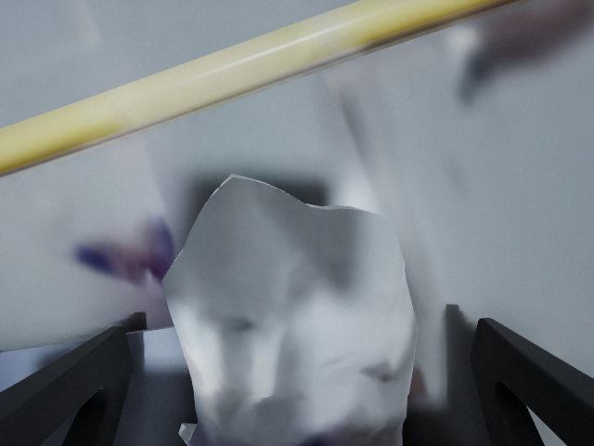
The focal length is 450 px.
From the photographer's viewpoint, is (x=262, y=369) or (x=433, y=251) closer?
(x=262, y=369)

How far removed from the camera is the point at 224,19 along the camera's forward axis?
13.3 cm

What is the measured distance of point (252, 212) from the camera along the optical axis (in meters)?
0.09

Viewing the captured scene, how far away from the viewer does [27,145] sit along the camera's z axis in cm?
12.6

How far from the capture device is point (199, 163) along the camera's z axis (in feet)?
0.43

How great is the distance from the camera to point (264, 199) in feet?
0.30

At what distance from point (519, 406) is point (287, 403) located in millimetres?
51

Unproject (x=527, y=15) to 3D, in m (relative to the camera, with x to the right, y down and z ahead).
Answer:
(0.067, -0.060, 0.130)

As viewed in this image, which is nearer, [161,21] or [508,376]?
[508,376]

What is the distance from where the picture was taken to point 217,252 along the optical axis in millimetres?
89

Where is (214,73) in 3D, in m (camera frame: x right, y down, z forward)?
(-0.023, -0.041, 0.124)

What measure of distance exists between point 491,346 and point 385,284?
2.8cm

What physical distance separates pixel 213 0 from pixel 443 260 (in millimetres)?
102

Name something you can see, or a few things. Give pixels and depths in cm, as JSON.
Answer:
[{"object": "yellow cable", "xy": [163, 89], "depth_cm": 12.4}, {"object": "plastic wrapper", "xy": [329, 287], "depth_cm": 9.7}]

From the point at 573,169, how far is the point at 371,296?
0.08 meters

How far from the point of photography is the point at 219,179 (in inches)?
5.20

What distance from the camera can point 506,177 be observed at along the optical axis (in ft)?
0.43
